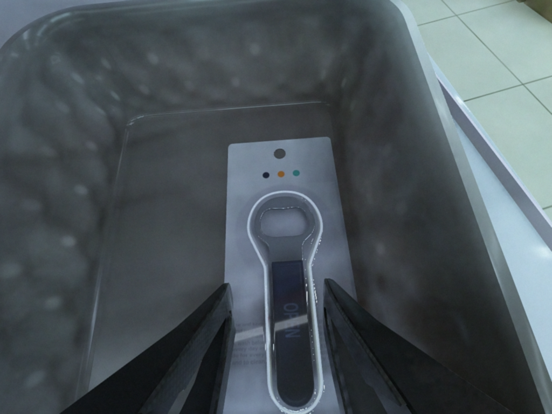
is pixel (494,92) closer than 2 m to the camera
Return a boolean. True
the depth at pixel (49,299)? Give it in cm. Estimated at 9.8 cm.
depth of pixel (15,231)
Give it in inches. Pixel (15,231) sits about 3.7 in away.
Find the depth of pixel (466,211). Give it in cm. 6.6 cm or so.
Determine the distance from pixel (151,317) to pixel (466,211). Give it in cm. It comes to 14.9 cm.
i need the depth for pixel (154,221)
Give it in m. It's about 0.131 m away.
